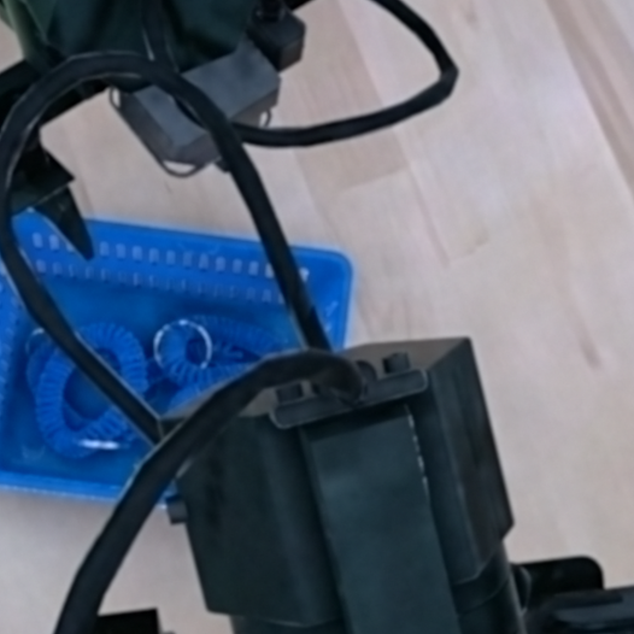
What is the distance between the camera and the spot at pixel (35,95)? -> Close to 38.1 cm.
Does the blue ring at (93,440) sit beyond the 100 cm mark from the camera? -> No.
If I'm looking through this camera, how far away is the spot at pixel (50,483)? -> About 68.0 cm.
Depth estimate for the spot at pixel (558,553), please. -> Looks like 74.5 cm.
